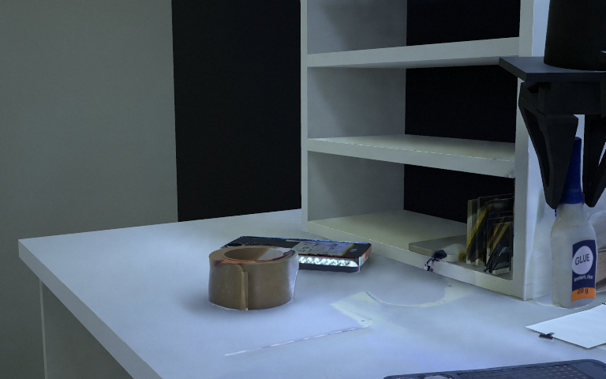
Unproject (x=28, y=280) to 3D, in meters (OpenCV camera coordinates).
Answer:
(-0.669, 0.222, 1.702)

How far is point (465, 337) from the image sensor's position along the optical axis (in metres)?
0.569

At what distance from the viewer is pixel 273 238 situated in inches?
34.07

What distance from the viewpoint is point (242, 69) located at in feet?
4.917

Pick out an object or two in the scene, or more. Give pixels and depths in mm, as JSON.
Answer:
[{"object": "brown tape roll", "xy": [237, 290], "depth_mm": 636}, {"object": "flat white rectangle", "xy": [592, 328], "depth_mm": 586}, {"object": "white glue bottle", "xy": [572, 259], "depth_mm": 489}]

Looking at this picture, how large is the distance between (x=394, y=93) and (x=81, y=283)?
21.26 inches

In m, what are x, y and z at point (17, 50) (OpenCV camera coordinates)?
(-0.665, -0.323, 1.628)

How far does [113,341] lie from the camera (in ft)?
1.940

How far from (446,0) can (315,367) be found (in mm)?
630

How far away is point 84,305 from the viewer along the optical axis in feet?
2.190

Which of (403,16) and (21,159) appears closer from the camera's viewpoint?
(403,16)

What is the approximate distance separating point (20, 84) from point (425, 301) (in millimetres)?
1296

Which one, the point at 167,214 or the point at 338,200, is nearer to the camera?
the point at 338,200

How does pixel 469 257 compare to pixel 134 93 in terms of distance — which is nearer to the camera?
pixel 469 257

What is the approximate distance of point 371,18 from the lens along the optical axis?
3.292 ft

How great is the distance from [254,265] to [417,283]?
190mm

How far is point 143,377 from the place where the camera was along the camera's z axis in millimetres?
529

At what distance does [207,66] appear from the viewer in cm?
165.2
